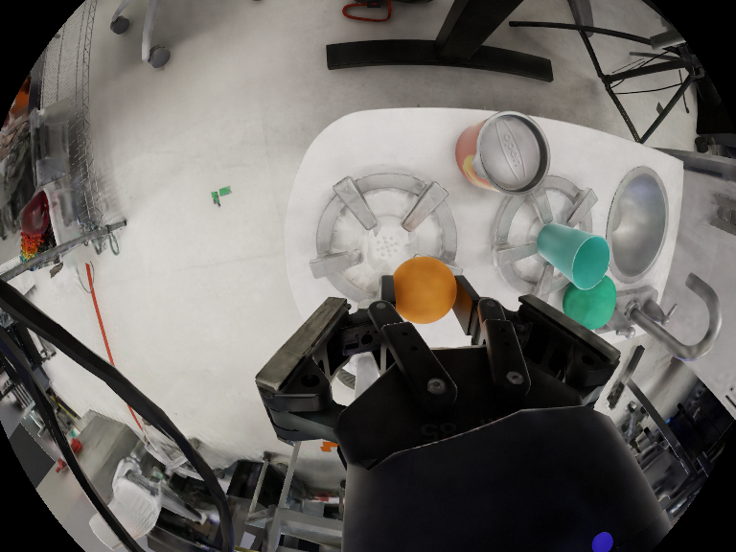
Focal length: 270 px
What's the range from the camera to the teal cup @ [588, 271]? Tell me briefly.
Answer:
19.2 cm.
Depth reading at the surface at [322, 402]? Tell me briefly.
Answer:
Depth: 7.6 cm.
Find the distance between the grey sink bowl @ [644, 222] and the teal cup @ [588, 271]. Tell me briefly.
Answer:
The distance is about 24.9 cm.
